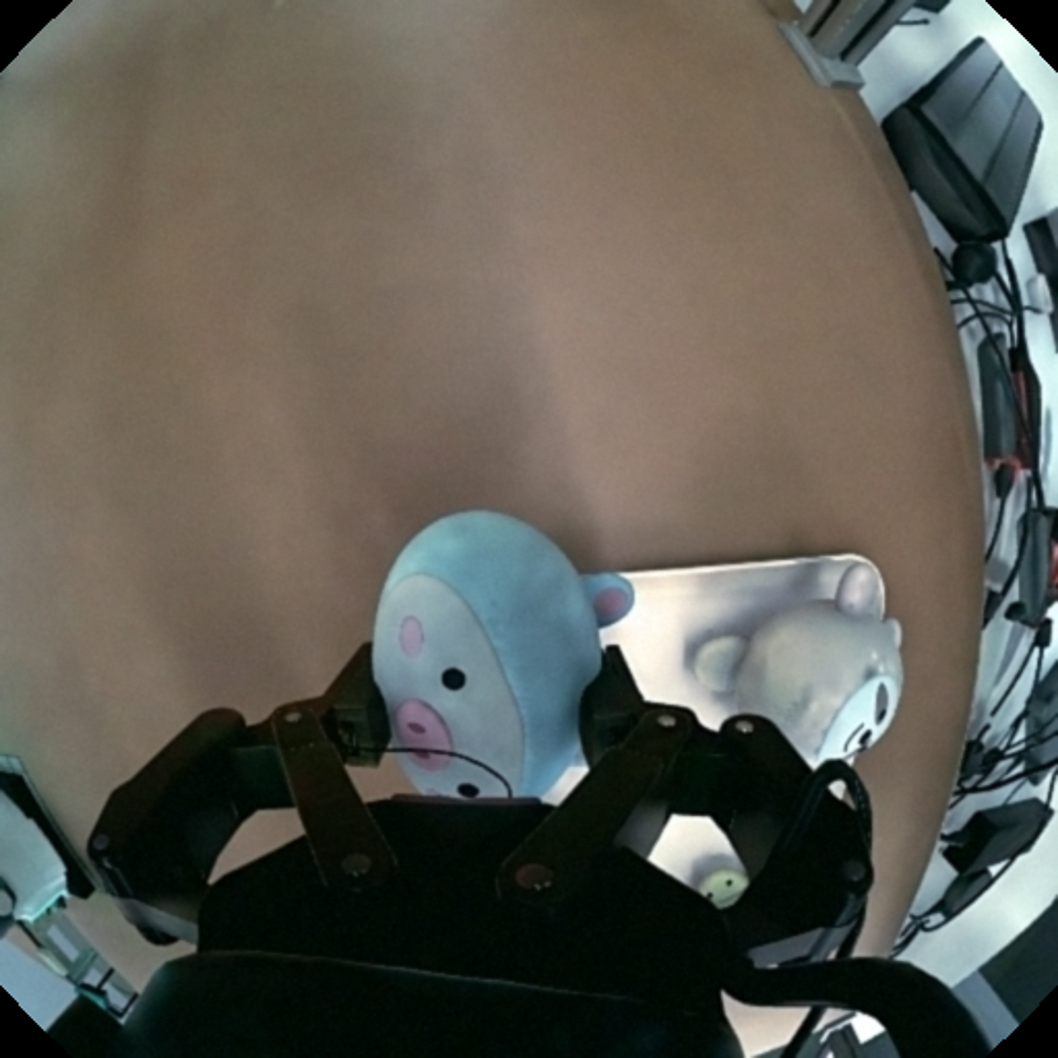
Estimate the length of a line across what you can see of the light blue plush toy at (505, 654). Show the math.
Physical span ≈ 6.3 cm
Edges: (376, 616), (592, 680)
Span in pixels = sqrt((592 - 376)^2 + (680 - 616)^2) = 225 px
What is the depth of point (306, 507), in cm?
23.2
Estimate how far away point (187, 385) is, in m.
0.22
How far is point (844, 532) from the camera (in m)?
0.24
